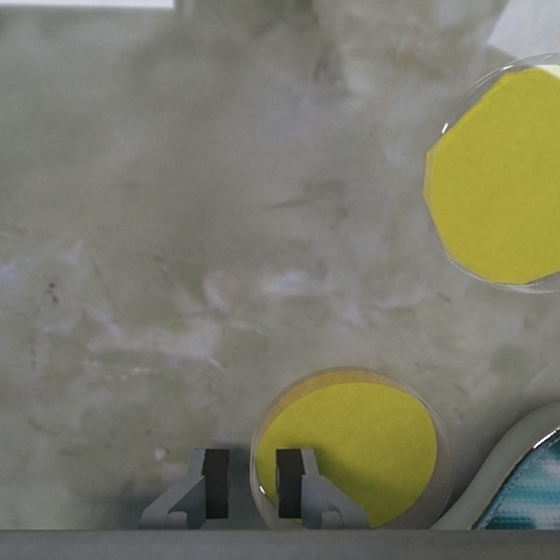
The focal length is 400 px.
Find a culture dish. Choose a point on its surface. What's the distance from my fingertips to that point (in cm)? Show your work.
Where the fingertips would meet: pixel (252, 461), depth ≈ 16.0 cm
Culture dish: pixel (527, 204), depth ≈ 15.5 cm
Ahead = object depth - fingertip depth = 15.5 - 16.0 = -0.5 cm
Right of the fingertips ≈ 10.8 cm
Down from the fingertips ≈ -10.3 cm
Distance = √(ahead² + right² + down²) = √((-0.5)² + 10.8² + (-10.3)²) = 14.9 cm
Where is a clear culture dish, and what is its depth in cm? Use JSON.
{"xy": [434, 500], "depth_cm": 16.9}
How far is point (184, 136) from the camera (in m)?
0.15
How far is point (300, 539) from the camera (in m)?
0.10
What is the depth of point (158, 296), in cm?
16.3
